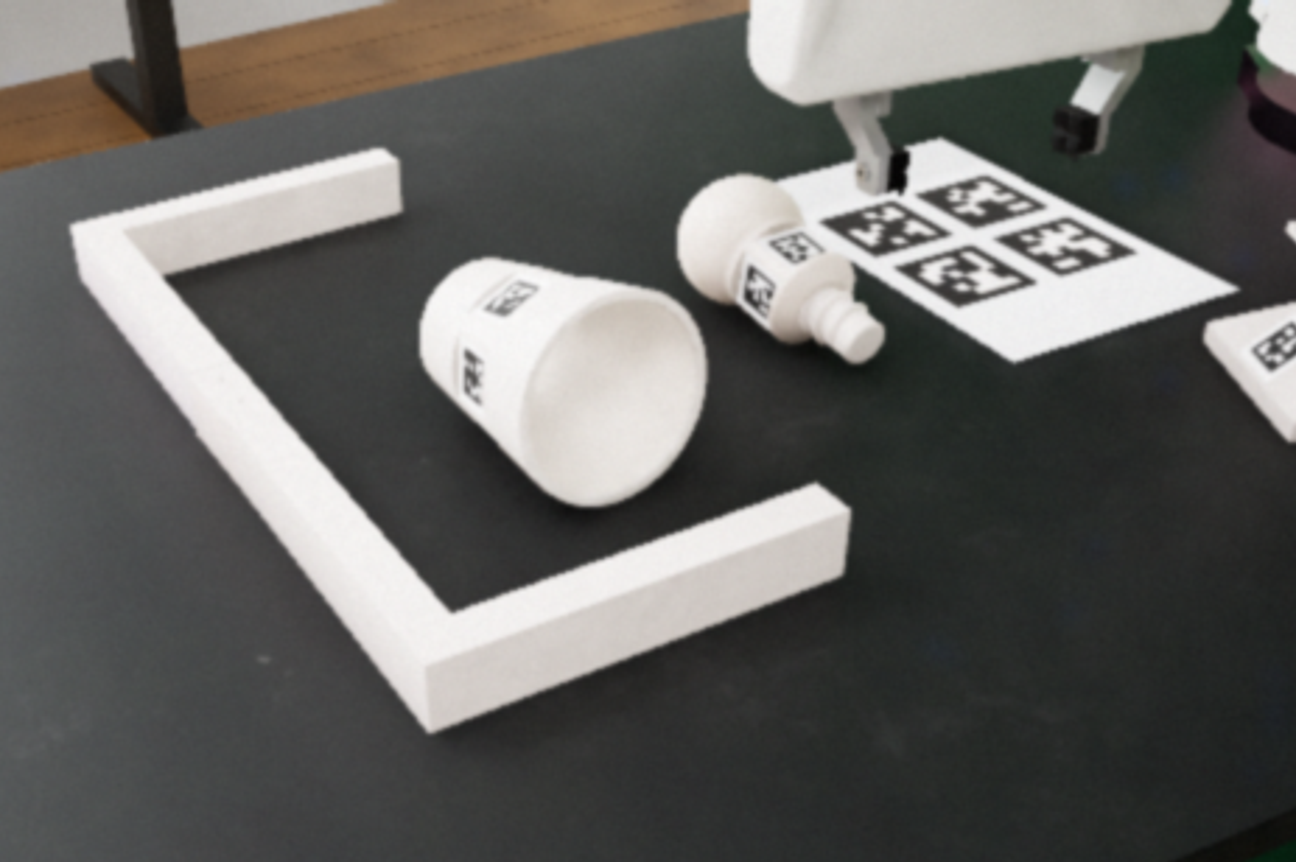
Estimate how far from the lens the white lamp shade at (594, 426) is. Answer in centimetres. Roughly is fine. Digits only.
Answer: 67
What's the overall length of the white lamp shade at (594, 426) in centimetres? Roughly is fine. Digits only.
Answer: 12
Please tell me the depth of the white light bulb at (737, 233) as seen from the camera. Answer in centimetres. Roughly is fine. Digits only.
Answer: 73
What's the actual width across the white lamp shade at (594, 426) in centimetres? Roughly is fine. Digits only.
Answer: 8
